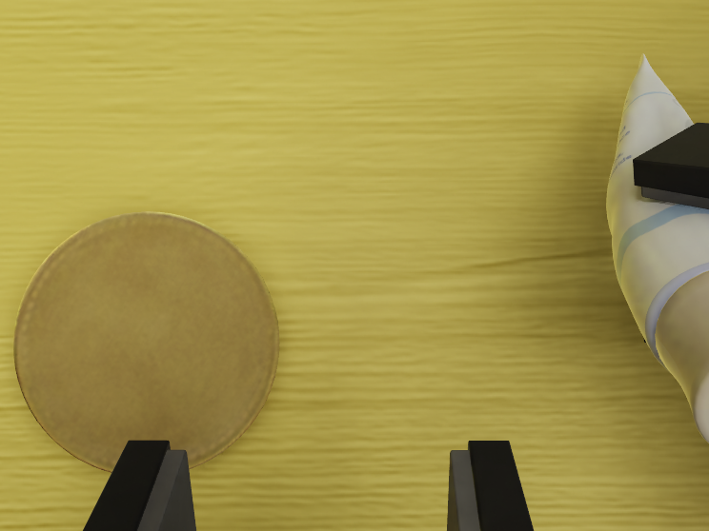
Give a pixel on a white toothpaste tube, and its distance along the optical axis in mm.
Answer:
(654, 245), 187 mm

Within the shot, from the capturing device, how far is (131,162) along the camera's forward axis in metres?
0.337

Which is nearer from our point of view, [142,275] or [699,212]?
[699,212]

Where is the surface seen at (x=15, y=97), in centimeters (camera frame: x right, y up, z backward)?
(-13.0, 6.5, -33.9)

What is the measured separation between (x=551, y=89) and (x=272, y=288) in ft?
0.435

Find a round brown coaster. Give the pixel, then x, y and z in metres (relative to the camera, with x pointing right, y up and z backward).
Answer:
(144,316), at (-0.079, -0.019, -0.331)

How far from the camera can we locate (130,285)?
331 millimetres

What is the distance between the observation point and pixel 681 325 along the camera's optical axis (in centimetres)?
16.5

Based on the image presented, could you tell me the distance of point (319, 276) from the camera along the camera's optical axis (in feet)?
1.091

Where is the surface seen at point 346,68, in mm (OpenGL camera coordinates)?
(-3, 76, -336)

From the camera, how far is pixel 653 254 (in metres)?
0.185

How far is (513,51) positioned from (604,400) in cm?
13.9

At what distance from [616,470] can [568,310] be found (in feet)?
0.208

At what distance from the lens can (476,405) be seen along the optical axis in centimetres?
32.9

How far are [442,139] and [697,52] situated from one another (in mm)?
105

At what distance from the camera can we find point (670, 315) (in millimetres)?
170

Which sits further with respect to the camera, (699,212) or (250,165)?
(250,165)

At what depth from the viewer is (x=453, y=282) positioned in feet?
1.086

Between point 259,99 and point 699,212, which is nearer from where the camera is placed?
point 699,212
